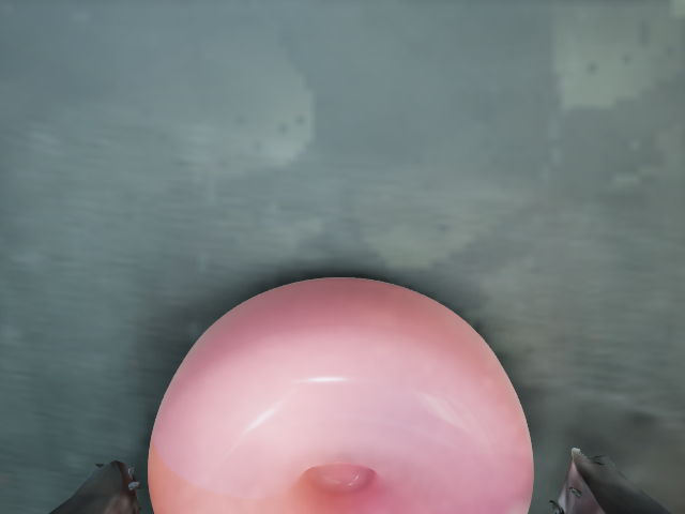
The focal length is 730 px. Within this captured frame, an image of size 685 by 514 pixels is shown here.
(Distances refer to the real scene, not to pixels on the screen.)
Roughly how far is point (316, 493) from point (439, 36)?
2.79 inches

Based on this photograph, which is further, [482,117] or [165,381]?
[165,381]

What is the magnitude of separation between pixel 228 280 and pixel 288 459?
0.032m

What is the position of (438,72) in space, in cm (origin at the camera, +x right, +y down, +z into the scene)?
(1.3, -2.6, 10.2)

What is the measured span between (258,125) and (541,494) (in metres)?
0.086

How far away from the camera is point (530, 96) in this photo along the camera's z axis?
103 mm

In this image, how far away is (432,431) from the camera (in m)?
0.096

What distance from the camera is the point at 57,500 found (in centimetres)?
13.9

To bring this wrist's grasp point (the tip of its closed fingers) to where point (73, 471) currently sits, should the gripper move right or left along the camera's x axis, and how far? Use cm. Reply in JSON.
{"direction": "left", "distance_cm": 5.1}

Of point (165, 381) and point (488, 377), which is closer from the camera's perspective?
point (488, 377)

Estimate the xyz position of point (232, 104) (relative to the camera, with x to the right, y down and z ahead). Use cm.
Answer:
(-1.6, -2.2, 10.4)

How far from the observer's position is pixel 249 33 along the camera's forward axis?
0.326 feet

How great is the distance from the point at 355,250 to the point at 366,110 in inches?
0.87

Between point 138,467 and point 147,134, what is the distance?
6.4 centimetres

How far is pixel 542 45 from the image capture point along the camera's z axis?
10.0 cm

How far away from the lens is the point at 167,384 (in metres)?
0.127

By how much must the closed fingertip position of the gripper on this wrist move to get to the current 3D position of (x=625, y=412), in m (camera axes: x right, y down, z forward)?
(0.048, -0.009, 0.007)

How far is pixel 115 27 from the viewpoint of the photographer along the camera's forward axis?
9.9cm

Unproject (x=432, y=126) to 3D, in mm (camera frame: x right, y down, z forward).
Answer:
(13, -19, 105)

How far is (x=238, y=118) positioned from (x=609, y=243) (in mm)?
60

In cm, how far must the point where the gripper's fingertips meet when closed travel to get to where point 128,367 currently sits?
4.2

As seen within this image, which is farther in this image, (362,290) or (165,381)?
(165,381)

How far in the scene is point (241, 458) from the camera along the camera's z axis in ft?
0.323

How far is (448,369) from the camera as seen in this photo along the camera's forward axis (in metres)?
0.097
